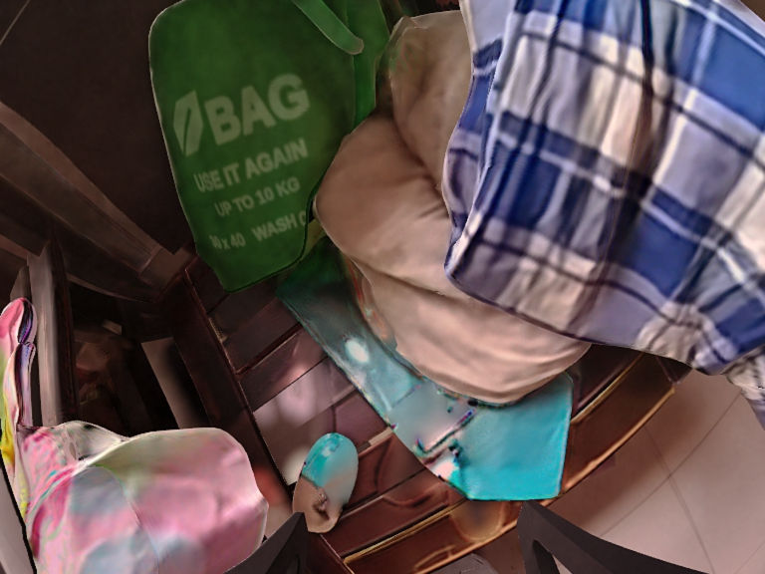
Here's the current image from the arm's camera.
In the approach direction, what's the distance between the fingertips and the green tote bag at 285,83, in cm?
21.4 centimeters
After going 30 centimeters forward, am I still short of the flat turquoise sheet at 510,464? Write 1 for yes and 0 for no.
0
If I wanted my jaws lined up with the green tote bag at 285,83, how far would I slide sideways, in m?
Left: 0.099 meters
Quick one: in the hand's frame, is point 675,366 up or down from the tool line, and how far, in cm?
Down: 3.5 centimeters
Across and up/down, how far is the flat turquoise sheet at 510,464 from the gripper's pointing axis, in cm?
Right: 11.4 centimeters, down: 12.6 centimeters
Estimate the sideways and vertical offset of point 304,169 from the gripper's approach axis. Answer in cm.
Left: 9.0 centimeters, up: 15.2 centimeters
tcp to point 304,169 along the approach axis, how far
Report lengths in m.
0.260 meters
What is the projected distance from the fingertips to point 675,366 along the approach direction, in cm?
16.2 centimeters
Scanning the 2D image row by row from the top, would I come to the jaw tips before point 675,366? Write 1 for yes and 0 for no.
0
